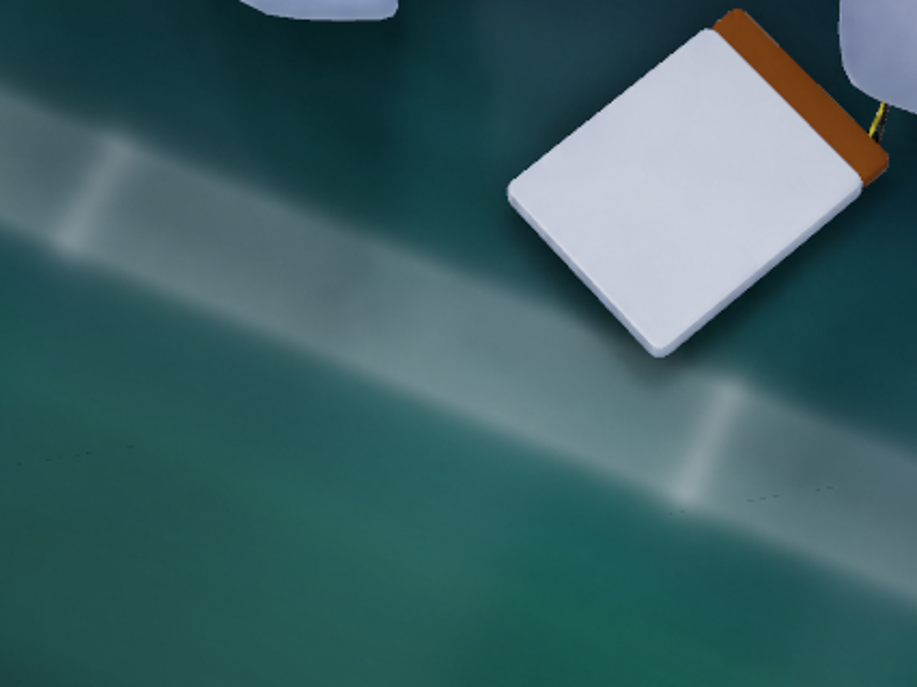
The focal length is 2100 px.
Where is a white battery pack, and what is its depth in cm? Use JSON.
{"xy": [741, 188], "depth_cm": 27.6}
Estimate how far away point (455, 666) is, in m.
0.261
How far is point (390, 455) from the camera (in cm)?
27.0
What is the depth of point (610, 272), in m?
0.272
